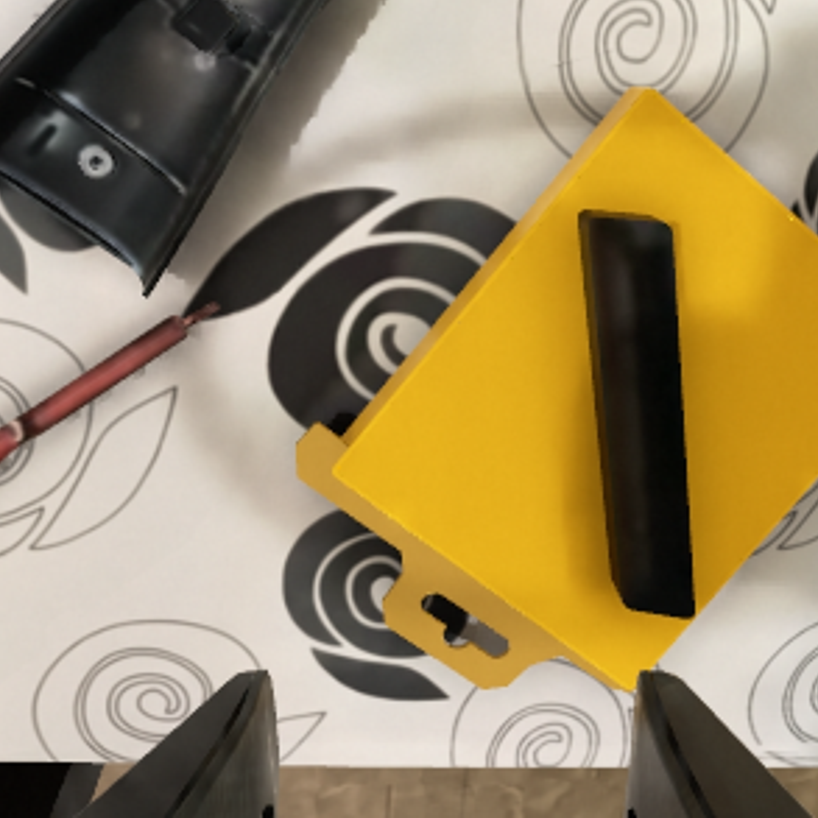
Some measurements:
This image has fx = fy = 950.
### Find the distance between the black case located at (649, 395) and the camera. A rough figure will do. Say it as you would aloud.
Twenty-three centimetres.

### How wide do my fingers need to spread to hold the black case located at (649, 395)? A rough figure will do. Say it as you would aloud.
Two centimetres.

### Compute the depth of the black plastic cover located at (115, 140) in camera coordinates. A rough figure will do. Say it as you would aloud.
Twenty-two centimetres.

